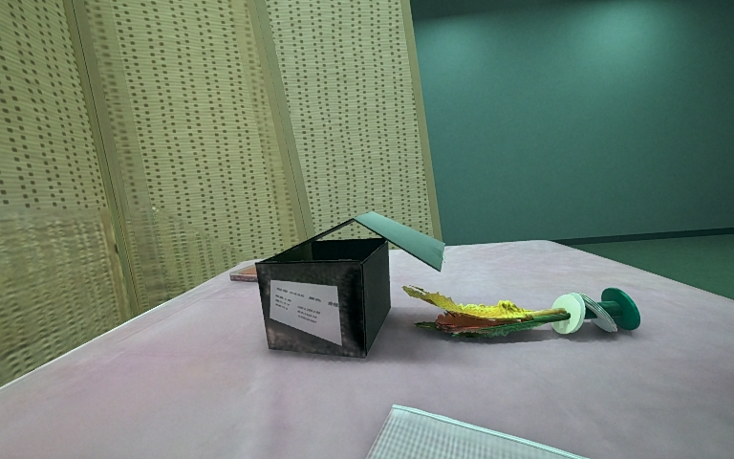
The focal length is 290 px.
Tell me the distance between the spot at (74, 422) and the feather shuttlecock @ (579, 305).
[a] 40.1cm
[b] 21.5cm
-> [a]
At what distance from the camera does the feather shuttlecock @ (579, 305) appear?
[a] 17.4cm
[b] 25.5cm
[c] 11.8cm
-> [b]
Nearer to camera: the black box @ (331, 299), or the spot at (380, 410)?
[a] the spot at (380, 410)
[b] the black box @ (331, 299)
-> [a]
The spot at (486, 448) and the spot at (160, 395): which is further from the camera?
[a] the spot at (486, 448)
[b] the spot at (160, 395)
-> [b]
In this image, which is closer: the spot at (323, 443) or the spot at (363, 289)?
[a] the spot at (323, 443)
[b] the spot at (363, 289)
-> [a]
